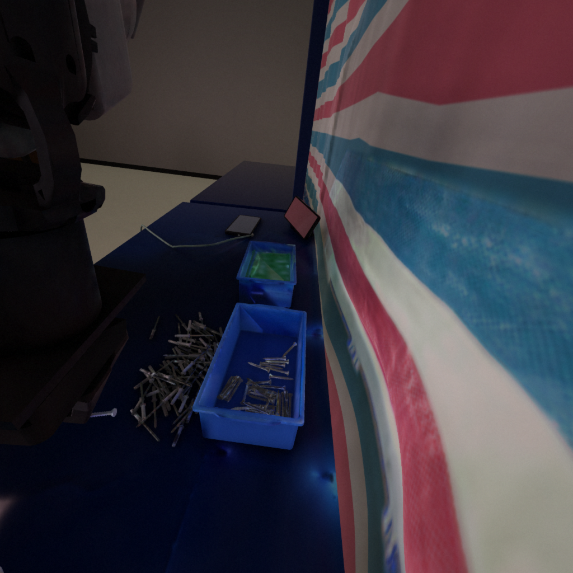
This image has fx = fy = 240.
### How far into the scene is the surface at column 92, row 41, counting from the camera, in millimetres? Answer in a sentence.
It's 93 millimeters away.

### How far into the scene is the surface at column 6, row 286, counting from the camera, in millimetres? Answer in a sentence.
It's 87 millimeters away.

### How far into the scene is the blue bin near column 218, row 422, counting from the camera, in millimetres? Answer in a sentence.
It's 208 millimeters away.

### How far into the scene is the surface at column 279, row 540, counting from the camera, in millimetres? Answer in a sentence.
It's 174 millimeters away.

